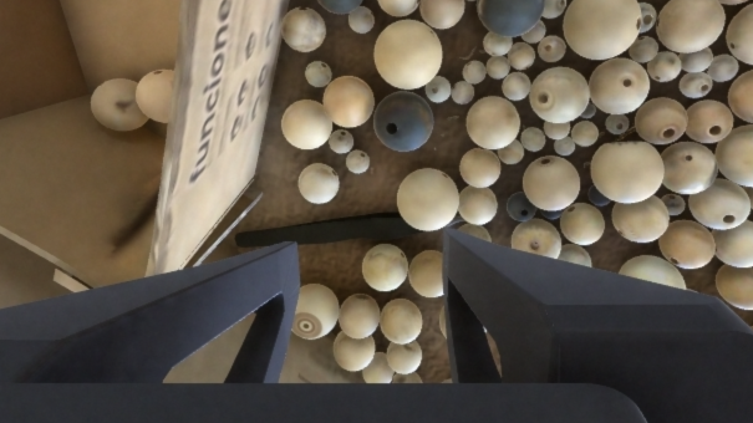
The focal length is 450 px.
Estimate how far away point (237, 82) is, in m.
0.173
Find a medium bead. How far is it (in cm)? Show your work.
Pixel: (652, 125)
Opposite edges: (661, 97), (661, 144)
Span in the image = 144 - 97 = 47 px
Real span: about 2.1 cm
Depth = focal length * real span / span in the image = 450 * 2.1 / 47 = 20.1 cm
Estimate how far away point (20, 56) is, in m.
0.190
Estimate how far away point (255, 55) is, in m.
0.187
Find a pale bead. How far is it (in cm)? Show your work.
Pixel: (402, 64)
Opposite edges: (408, 20), (408, 89)
Span in the image = 89 - 20 = 69 px
Real span: about 2.9 cm
Depth = focal length * real span / span in the image = 450 * 2.9 / 69 = 18.9 cm
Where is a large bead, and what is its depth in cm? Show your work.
Pixel: (554, 105)
Opposite edges: (538, 115), (579, 74)
Span in the image = sqrt((579 - 538)^2 + (115 - 74)^2) = 58 px
Real span: about 2.4 cm
Depth = focal length * real span / span in the image = 450 * 2.4 / 58 = 18.6 cm
